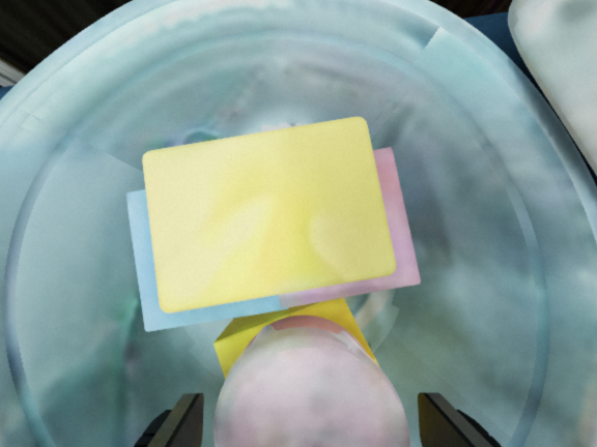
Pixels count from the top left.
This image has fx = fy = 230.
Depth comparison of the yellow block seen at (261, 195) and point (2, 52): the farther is point (2, 52).
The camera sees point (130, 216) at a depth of 10.6 centimeters.
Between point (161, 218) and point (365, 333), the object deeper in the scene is point (365, 333).
